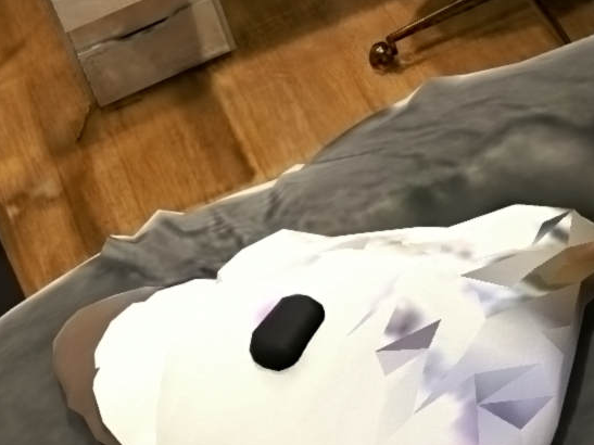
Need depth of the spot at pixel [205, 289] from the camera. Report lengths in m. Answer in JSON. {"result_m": 2.82}
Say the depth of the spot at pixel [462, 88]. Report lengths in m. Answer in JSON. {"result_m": 3.14}
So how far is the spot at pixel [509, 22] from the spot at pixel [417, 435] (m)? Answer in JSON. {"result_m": 2.08}
